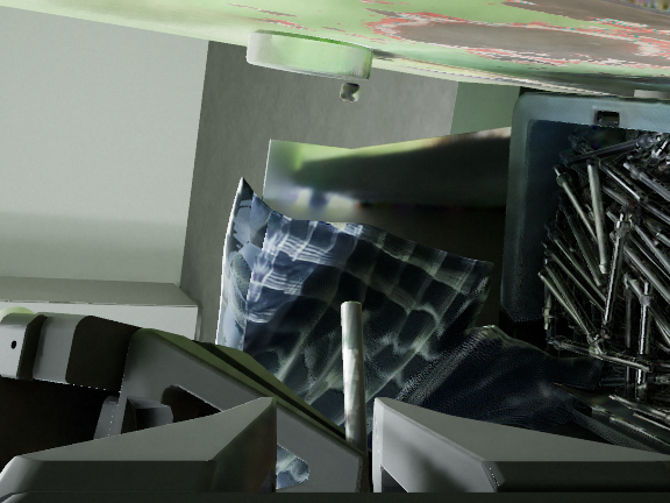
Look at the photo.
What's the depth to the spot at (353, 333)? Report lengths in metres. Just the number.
0.241

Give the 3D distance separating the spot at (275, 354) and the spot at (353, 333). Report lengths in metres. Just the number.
0.356

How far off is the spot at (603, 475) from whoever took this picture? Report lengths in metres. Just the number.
0.072

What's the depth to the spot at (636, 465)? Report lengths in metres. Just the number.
0.074

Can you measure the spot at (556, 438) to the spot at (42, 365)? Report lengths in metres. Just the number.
0.185

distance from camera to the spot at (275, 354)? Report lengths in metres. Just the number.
0.590

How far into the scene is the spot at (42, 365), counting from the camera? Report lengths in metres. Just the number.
0.241

